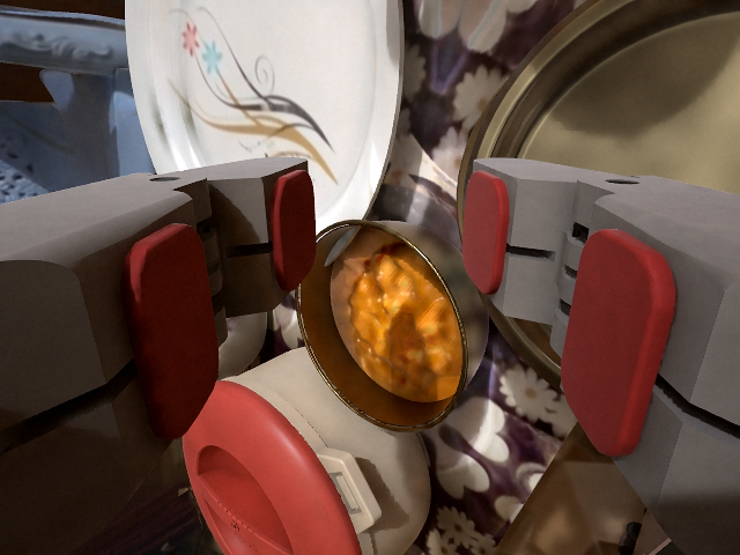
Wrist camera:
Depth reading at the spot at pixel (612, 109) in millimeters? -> 143
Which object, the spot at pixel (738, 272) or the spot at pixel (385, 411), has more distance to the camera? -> spot at pixel (385, 411)
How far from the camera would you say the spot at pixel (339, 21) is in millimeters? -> 258
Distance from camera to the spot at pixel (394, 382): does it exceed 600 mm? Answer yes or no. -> no
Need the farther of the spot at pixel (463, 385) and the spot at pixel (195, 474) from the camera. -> spot at pixel (195, 474)
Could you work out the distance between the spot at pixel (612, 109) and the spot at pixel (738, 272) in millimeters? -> 122
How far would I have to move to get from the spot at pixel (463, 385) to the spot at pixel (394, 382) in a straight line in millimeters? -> 71
